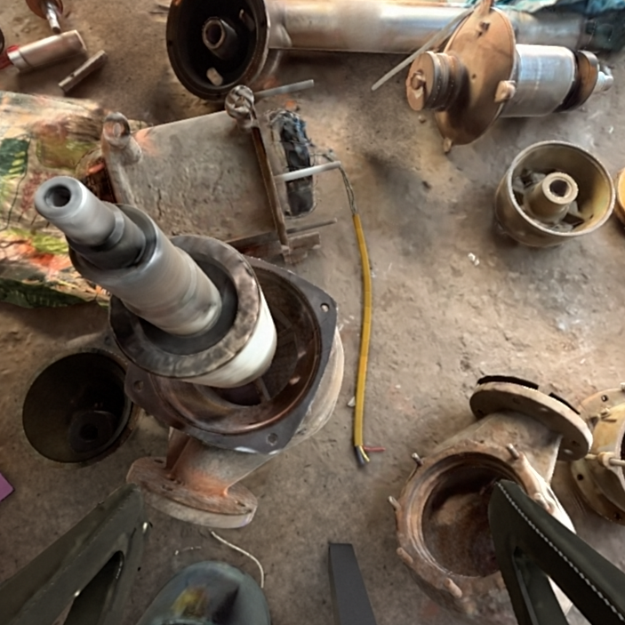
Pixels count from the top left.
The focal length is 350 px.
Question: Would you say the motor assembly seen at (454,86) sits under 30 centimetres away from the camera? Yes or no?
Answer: no

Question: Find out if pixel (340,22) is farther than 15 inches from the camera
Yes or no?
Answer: yes

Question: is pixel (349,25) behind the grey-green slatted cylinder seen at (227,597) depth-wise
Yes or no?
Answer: yes

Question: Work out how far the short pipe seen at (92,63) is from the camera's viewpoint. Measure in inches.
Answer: about 36.4 inches

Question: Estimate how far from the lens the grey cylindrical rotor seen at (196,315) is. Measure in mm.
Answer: about 217 millimetres

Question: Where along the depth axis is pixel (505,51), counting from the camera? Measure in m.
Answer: about 0.678 metres

